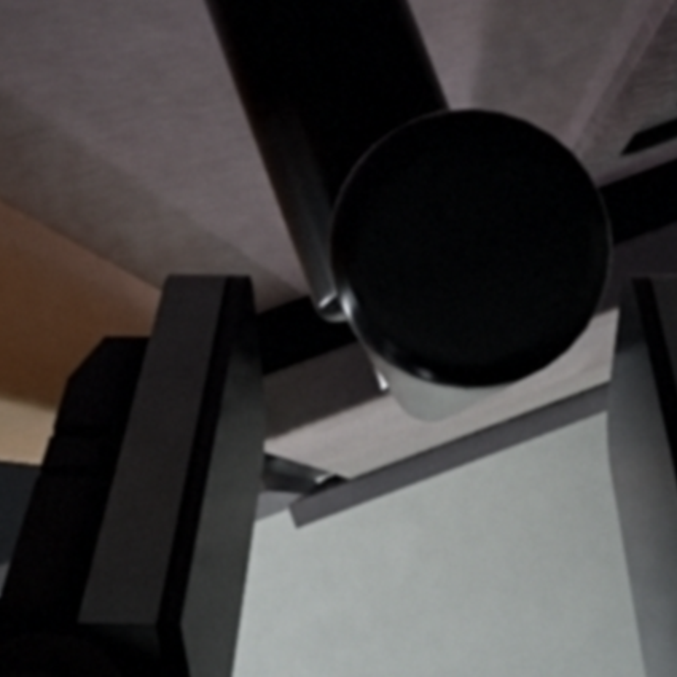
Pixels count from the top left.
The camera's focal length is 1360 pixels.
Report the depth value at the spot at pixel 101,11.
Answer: 0.111 m
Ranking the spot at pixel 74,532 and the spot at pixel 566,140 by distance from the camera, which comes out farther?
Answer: the spot at pixel 566,140
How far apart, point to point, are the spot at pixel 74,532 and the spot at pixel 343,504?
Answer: 0.596 m
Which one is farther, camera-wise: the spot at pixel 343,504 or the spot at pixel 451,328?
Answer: the spot at pixel 343,504
